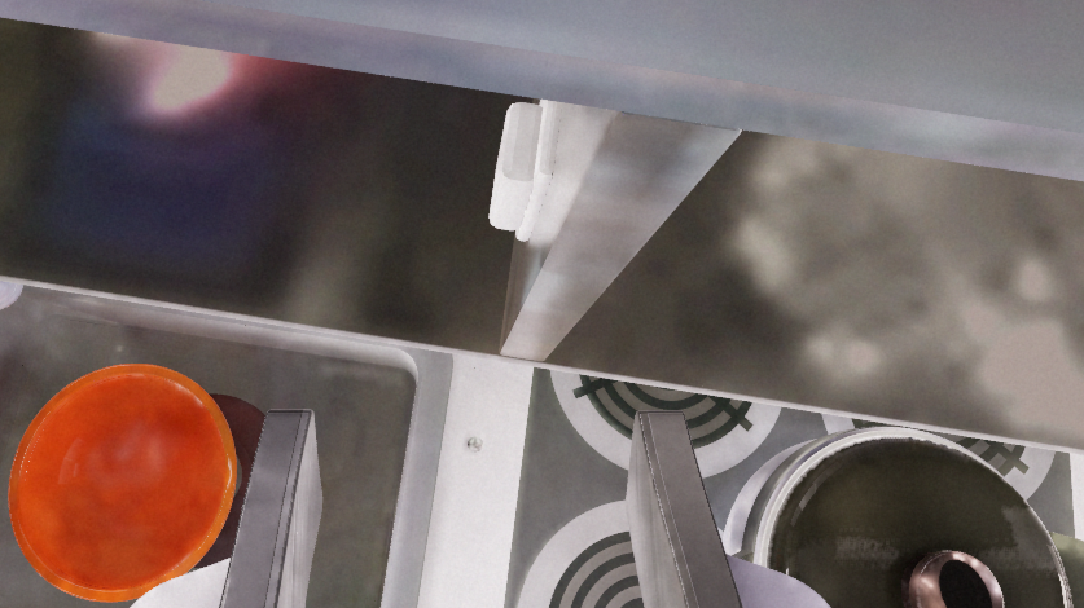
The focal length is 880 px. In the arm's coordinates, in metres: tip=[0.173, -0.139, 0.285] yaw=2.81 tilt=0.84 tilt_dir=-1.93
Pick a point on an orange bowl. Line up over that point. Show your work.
Orange bowl: pixel (124, 448)
Going straight down, the gripper lands at: (447, 475)
Error right in the image ~ -0.171 m
Error up in the image ~ 0.015 m
Image right, in the arm's axes = (cos(yaw), sin(yaw)) = (cos(2.81), sin(2.81)) = (-0.946, 0.326)
Image up, in the arm's axes = (-sin(yaw), cos(yaw)) = (-0.326, -0.946)
Move = error right * image right + error up * image up = -0.171 * (-0.946, 0.326) + 0.015 * (-0.326, -0.946) = (0.157, -0.070) m
New position = tip + move = (0.173, -0.139) + (0.157, -0.070) = (0.330, -0.209) m
Length of the move = sqrt(0.157**2 + (-0.070)**2) = 0.172 m
Lined up to begin with (within 0.02 m)? 0.172 >= 0.02, so no
